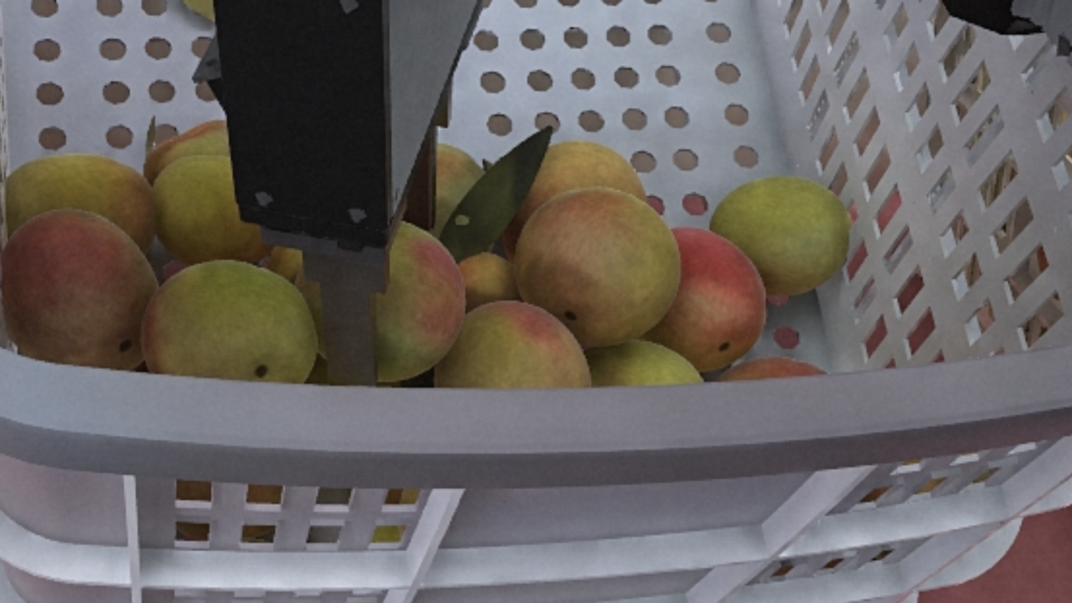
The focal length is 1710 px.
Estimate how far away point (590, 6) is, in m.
0.742
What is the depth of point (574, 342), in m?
0.589
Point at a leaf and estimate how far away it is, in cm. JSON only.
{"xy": [514, 187], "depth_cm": 64.1}
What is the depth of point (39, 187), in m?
0.611
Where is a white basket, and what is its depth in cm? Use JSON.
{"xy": [541, 541], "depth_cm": 46.1}
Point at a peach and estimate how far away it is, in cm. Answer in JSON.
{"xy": [627, 247], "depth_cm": 58.9}
